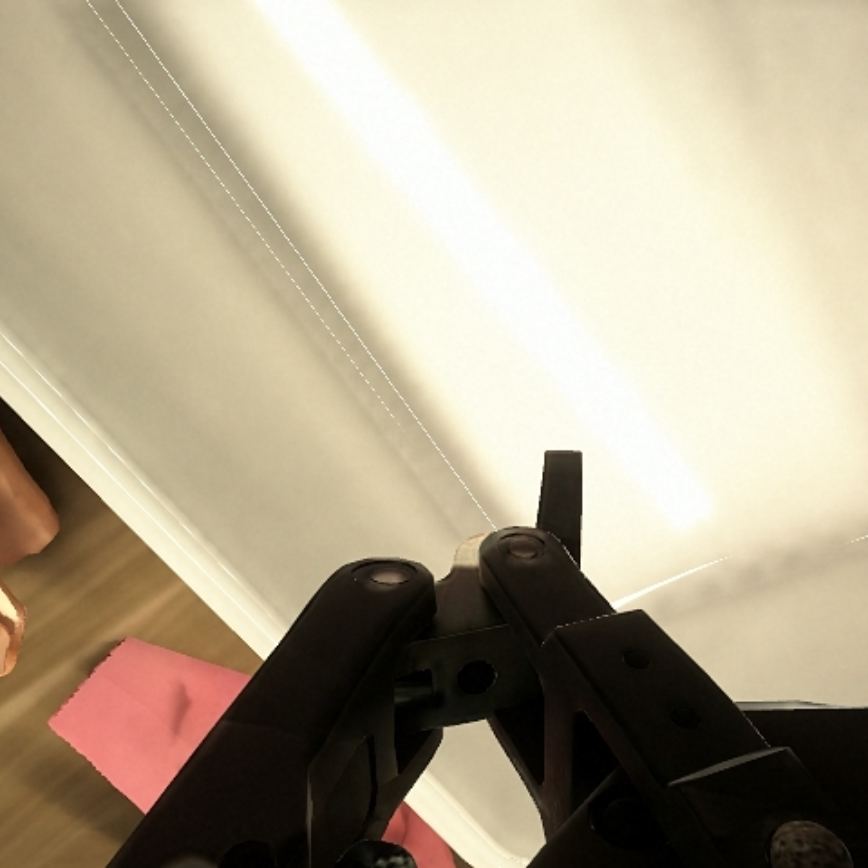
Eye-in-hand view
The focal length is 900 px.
Prompt: How far is the fingertip position from point (147, 469) (mm)?
Response: Approximately 133 mm.

Prompt: point (447, 132) less than 60 mm from the end effector fingertips
Answer yes or no.
Response: No.

Prompt: How far in the gripper's pointing direction does point (187, 245) lie beyond the fingertips (mm)?
Response: Approximately 90 mm.

